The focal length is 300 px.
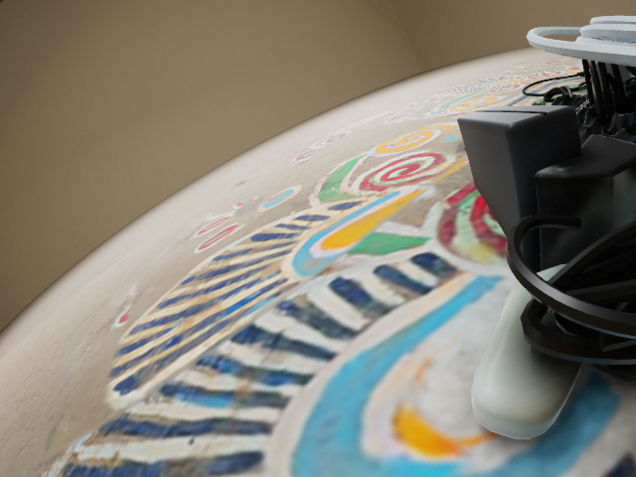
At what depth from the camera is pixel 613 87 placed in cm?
8.2

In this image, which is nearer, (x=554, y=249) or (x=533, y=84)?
(x=554, y=249)

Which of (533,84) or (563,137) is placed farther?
(533,84)

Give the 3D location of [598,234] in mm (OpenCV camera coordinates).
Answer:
(84, -1, 61)

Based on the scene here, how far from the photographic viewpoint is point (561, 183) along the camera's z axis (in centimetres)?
6.3

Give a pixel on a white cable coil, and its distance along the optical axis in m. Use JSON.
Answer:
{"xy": [592, 50], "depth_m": 0.057}

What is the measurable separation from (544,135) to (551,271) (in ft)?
0.129

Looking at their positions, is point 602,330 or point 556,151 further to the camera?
point 556,151

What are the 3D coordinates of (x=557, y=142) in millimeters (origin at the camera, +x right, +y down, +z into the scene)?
(71, -28, 64)

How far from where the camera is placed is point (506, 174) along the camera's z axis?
3.30 inches

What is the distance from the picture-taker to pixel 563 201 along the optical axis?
0.214 ft

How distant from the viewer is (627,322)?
0.024 metres

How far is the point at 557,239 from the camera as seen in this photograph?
7.2 centimetres

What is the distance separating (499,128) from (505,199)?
3.1 centimetres

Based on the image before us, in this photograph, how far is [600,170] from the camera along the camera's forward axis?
0.176 ft

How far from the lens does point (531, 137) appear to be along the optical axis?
0.066 meters

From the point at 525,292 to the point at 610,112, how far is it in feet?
0.399
